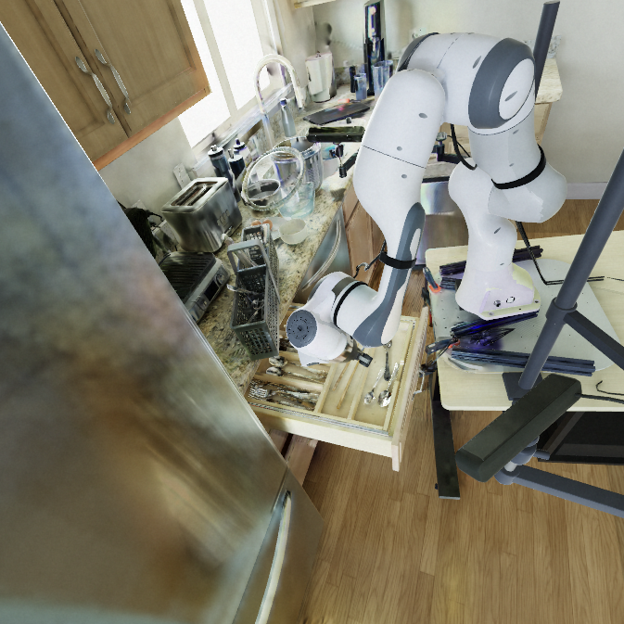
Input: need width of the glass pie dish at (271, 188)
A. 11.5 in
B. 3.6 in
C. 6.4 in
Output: A. 11.5 in
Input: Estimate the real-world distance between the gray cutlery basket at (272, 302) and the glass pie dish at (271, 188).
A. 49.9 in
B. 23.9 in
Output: B. 23.9 in
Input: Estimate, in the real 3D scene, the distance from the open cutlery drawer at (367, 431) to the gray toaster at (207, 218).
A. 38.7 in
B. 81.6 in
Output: A. 38.7 in
